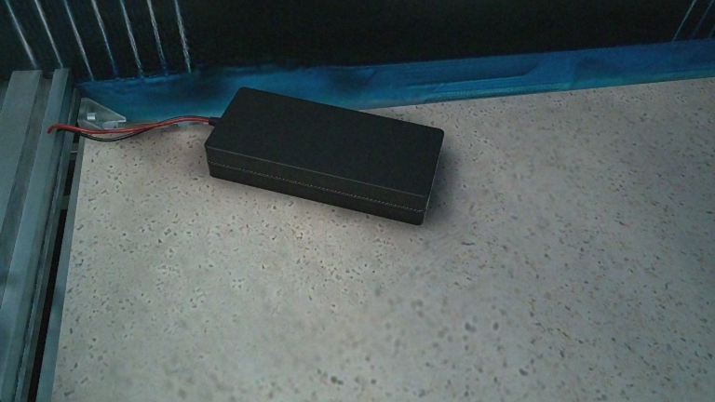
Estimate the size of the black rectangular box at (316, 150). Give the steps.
Actual span ~ 14.2 cm
Edges: (214, 127), (433, 178)
Span in the image = sqrt((433 - 214)**2 + (178 - 127)**2) = 225 px
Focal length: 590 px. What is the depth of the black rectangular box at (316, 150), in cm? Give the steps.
Distance from the camera = focal length * actual span / span in the image = 590 * 14.2 / 225 = 37.2 cm
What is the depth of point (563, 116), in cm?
44.8
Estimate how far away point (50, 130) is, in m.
0.401
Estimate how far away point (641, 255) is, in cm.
36.6
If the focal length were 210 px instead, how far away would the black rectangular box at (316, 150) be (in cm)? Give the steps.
Distance from the camera = focal length * actual span / span in the image = 210 * 14.2 / 225 = 13.3 cm
